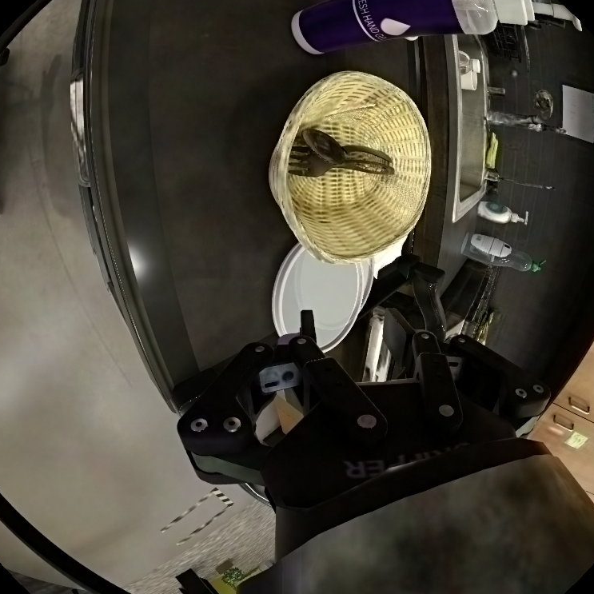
nearest to cam (the fork @ (316, 169)|the clear dish soap bottle @ (473, 242)):
The fork.
measured depth of the white soap pump bottle @ (502, 215):
632 mm.
the fork @ (316, 169) to the surface at (449, 37) dist:
433 mm.
farther from lens, the surface at (384, 114) or the surface at (199, 84):
The surface at (384, 114).
the surface at (181, 374) vs the surface at (449, 37) nearer camera:
The surface at (181, 374).
the surface at (117, 247) z-depth:
132 mm.
